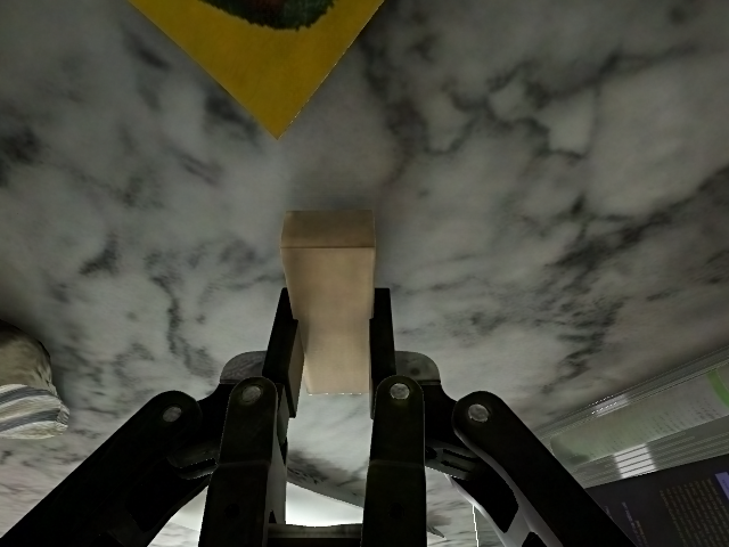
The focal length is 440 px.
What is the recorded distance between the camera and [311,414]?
242 mm

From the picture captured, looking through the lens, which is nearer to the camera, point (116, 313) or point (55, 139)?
point (55, 139)

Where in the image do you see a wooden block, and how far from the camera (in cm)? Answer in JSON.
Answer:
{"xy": [332, 255], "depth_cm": 11.3}

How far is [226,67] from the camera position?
8.3 cm

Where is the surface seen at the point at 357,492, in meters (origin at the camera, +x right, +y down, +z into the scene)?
(-0.006, 0.168, 0.337)

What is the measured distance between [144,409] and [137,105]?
0.077m

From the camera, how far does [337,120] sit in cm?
11.7

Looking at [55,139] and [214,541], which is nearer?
[214,541]

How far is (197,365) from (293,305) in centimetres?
10.4

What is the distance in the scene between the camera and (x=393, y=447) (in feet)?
0.320

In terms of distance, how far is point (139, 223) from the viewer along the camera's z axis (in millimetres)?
144

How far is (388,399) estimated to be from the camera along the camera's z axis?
0.107m

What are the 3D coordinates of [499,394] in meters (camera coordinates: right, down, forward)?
(0.068, 0.062, 0.224)

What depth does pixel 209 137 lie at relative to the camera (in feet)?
0.398

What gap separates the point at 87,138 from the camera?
122 millimetres

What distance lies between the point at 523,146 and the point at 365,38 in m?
0.052

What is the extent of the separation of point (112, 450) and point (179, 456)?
0.015 metres

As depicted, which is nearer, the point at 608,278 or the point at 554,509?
the point at 554,509
